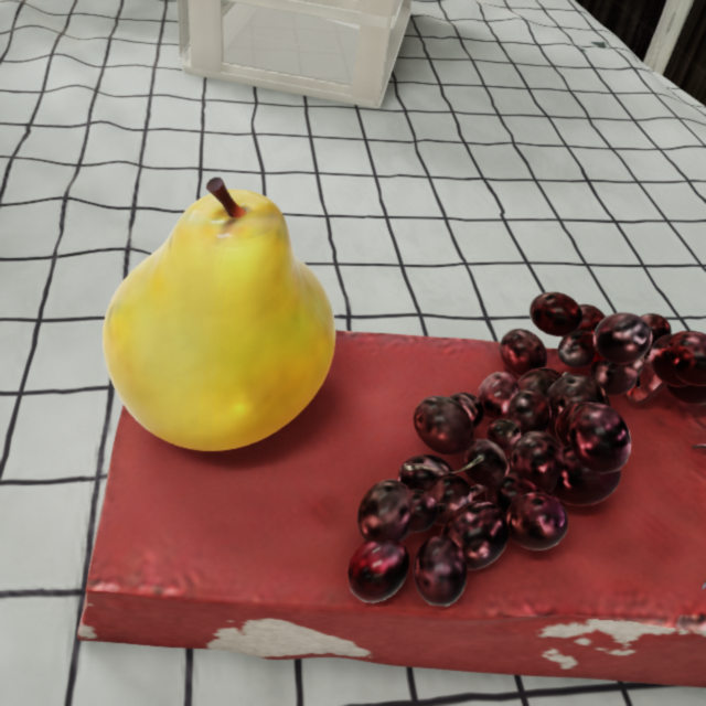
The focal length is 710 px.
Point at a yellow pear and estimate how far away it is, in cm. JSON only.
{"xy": [196, 312], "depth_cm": 19.4}
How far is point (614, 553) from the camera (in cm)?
23.4
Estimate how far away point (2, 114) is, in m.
0.479
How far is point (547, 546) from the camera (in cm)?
21.0
